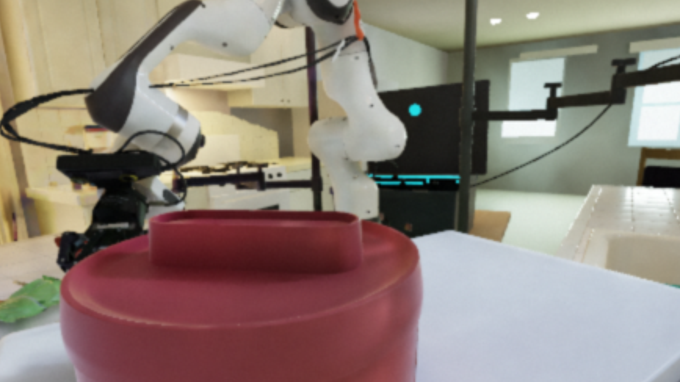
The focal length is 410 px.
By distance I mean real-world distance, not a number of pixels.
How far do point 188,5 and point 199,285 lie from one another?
2.203ft

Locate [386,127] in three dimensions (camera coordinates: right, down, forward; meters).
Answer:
(0.101, -0.137, 0.916)

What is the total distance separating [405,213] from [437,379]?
1099 mm

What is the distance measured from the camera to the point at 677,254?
1.042 metres

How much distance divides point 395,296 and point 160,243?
0.083 metres

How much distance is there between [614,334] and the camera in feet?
0.649

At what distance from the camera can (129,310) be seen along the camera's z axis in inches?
4.20

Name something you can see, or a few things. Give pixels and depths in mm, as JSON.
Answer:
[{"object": "green sachet", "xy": [35, 287], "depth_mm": 748}, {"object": "red round container", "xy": [198, 342], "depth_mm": 90}]

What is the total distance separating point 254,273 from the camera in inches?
5.22

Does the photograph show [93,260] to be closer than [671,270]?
Yes

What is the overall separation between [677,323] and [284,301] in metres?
0.216

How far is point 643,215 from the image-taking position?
1314mm

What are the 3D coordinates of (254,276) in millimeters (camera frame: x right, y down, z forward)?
(-28, 28, 130)

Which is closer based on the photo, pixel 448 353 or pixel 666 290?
pixel 448 353

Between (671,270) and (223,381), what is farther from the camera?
(671,270)

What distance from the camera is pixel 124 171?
59.7 cm

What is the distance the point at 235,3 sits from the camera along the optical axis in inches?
27.87

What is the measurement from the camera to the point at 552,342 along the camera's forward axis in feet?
0.630
